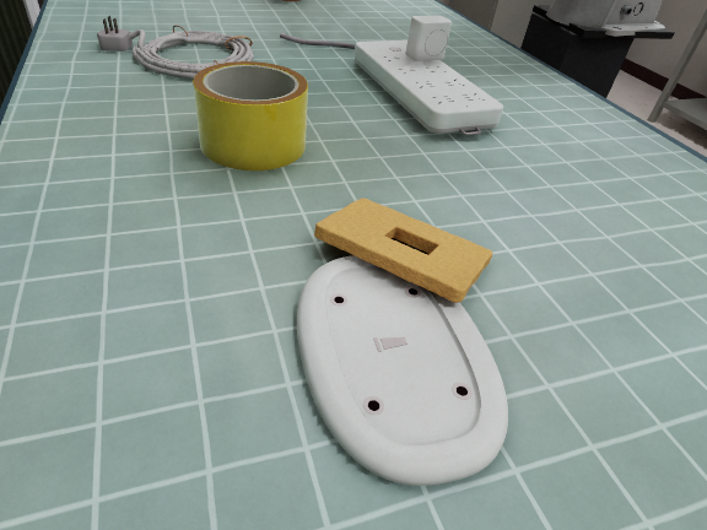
Prompt: how far away is the white plug at (x=430, y=33) from the point at (x=185, y=144)
A) 23.2 cm B) 33.3 cm
Response: B

Prompt: More than 80 cm between the camera and the white plug at (x=430, y=33)?
A) Yes B) No
Response: B

Prompt: At what distance from the camera does the yellow tape roll at (x=247, y=135) appear?
A) 40.3 cm B) 83.2 cm
Response: A

Prompt: Please identify which of the coiled cable at (x=149, y=52) and the yellow sponge block at (x=441, y=272) is nearest the camera.
A) the yellow sponge block B) the coiled cable
Response: A

Prompt: Relative to the camera, is the point at (x=255, y=9) nearer than the power strip at (x=444, y=112)?
A) Yes B) No
Response: B

Prompt: Could you figure out which of the point at (x=578, y=324) and the point at (x=338, y=71) is farther away?
A) the point at (x=338, y=71) B) the point at (x=578, y=324)
Response: A

Prompt: Distance, the yellow tape roll at (x=247, y=135) to the yellow sponge block at (x=441, y=272)?
A) 20.5 cm B) 29.4 cm
Response: A

Prompt: Is the point at (x=185, y=144) or the point at (x=96, y=350) the nearer one?
A) the point at (x=96, y=350) B) the point at (x=185, y=144)
Response: A

